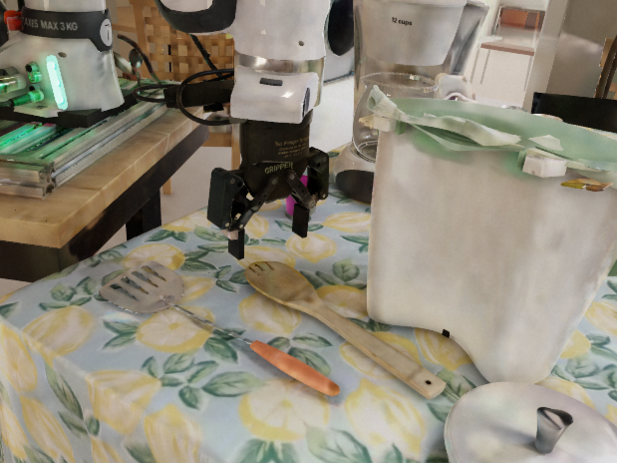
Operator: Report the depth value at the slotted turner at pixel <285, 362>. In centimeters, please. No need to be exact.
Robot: 51
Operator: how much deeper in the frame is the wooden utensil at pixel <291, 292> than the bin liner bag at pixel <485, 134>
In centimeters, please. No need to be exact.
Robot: 21
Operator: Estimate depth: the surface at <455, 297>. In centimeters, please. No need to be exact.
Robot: 55
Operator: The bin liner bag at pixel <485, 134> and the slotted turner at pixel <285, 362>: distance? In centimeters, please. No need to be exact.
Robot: 27
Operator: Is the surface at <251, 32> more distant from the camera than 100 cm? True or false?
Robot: False
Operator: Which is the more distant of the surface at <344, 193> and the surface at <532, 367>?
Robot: surface at <344, 193>
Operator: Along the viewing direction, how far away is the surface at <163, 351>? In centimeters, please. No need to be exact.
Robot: 53
